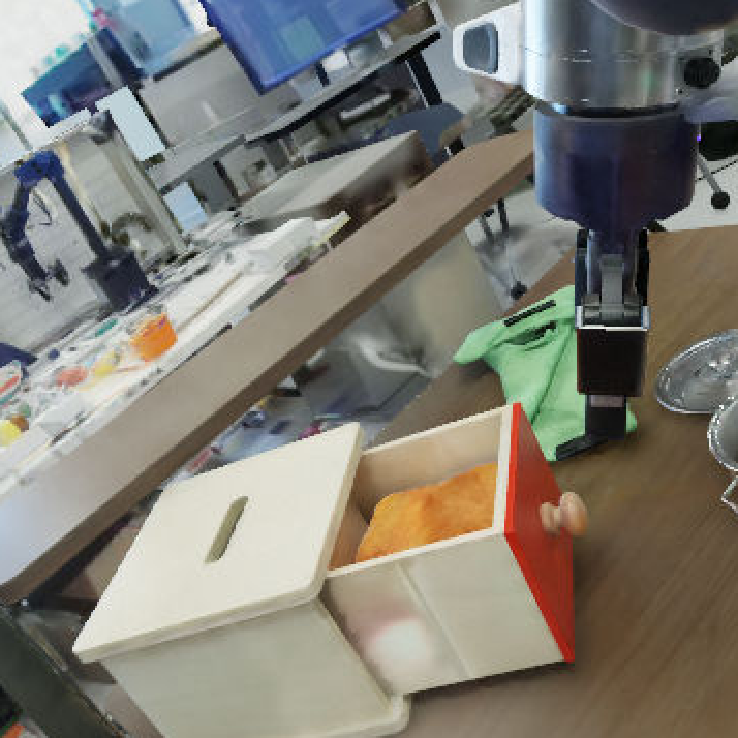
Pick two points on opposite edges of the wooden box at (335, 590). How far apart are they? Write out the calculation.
Real span ≈ 27.0 cm
Opposite edges: (105, 668), (584, 506)
Span in pixels = √((584 − 105)² + (668 − 506)²) = 506 px
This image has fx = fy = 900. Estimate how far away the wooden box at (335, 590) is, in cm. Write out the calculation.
Distance from the camera = focal length × real span / span in pixels = 900 × 27.0 / 506 = 48.0 cm
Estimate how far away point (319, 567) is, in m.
0.45
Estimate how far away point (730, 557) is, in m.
0.47
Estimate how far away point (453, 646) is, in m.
0.46
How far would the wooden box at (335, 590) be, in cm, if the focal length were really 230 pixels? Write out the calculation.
Distance from the camera = focal length × real span / span in pixels = 230 × 27.0 / 506 = 12.3 cm
